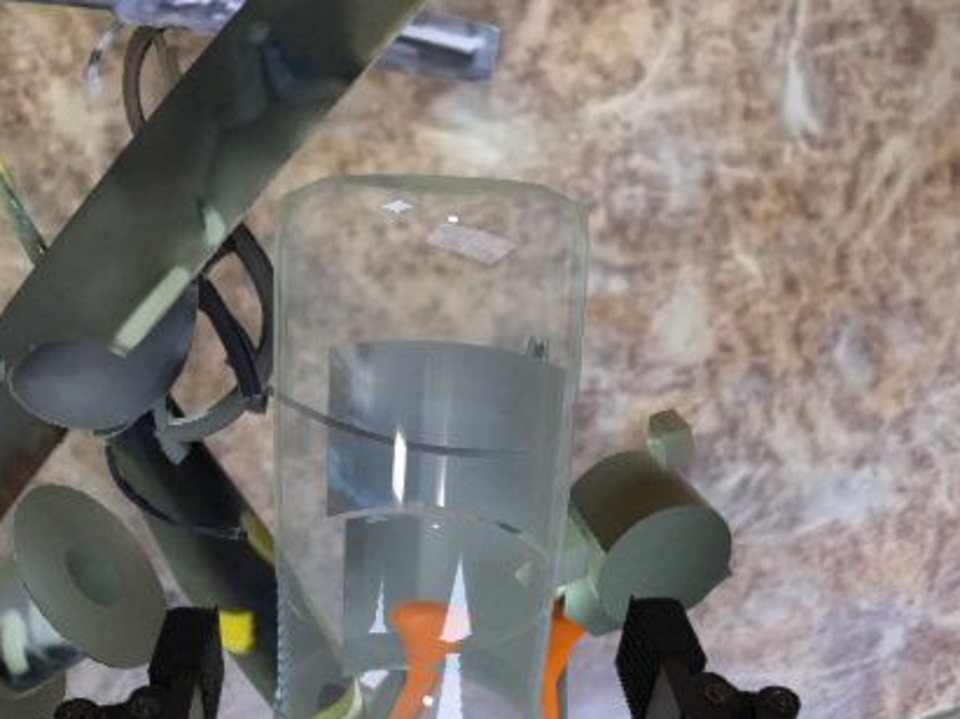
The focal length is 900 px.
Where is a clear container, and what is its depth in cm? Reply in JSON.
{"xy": [480, 341], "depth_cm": 14.8}
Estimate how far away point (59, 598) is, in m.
0.19
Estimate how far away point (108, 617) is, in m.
0.20
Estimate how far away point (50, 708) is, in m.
0.22
